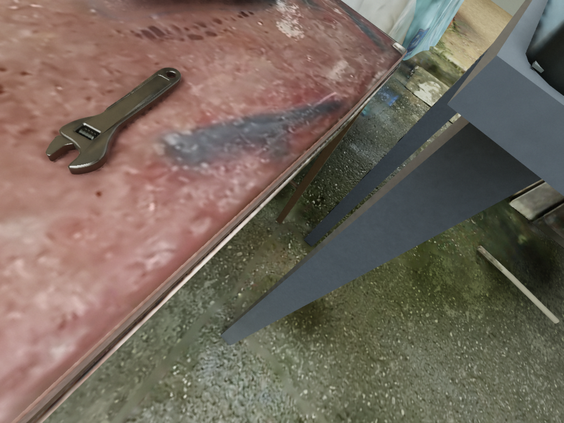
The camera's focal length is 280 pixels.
I'm wondering how far the spot at pixel (478,411) is from the adjustable wrench located at (91,147). Answer: 1.398m.
So how far away from us is the adjustable wrench located at (91,147) in this picture? Answer: 0.224m.
How far away does the spot at pixel (478,411) sit from the point where this was shot? Answer: 1.010m.
From where this photo was taken, how far away is the spot at pixel (229,350)? Answer: 0.851m.
Compute the depth of the spot at pixel (91,64) in camera coordinates. Answer: 0.277m.
